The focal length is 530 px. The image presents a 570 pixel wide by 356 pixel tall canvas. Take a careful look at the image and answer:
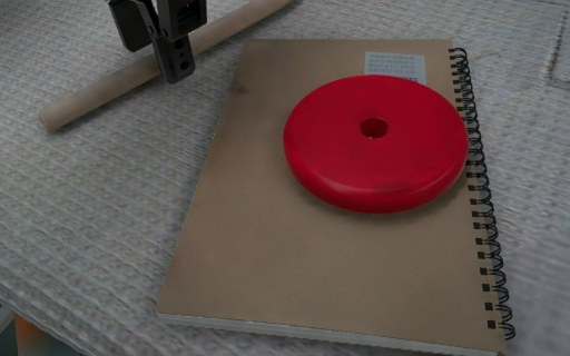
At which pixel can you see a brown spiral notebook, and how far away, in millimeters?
(405, 287), 234 millimeters

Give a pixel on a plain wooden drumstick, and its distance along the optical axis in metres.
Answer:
[92, 91], 0.341 metres

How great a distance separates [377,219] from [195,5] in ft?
0.505

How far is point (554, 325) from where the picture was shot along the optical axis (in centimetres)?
23.1

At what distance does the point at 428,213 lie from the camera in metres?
0.260

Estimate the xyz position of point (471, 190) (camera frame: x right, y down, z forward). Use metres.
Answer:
(0.093, 0.006, 0.267)

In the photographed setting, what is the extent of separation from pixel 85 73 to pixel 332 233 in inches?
9.05

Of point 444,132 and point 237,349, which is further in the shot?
point 444,132

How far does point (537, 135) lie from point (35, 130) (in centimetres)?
30.9

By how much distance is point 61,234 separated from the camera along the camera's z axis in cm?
28.5

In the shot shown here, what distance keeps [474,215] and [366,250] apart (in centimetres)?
5.6

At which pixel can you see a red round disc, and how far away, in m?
(384, 170), 0.260 m

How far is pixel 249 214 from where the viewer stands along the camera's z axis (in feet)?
0.878

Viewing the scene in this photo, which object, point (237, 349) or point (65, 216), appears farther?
point (65, 216)

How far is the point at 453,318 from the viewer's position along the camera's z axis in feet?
0.730

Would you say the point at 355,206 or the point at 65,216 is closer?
the point at 355,206

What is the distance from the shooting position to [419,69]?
13.13 inches

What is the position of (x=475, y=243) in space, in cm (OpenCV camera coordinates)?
(8.8, 3.0, 24.6)

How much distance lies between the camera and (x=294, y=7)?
16.40 inches

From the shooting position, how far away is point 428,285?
0.234 m
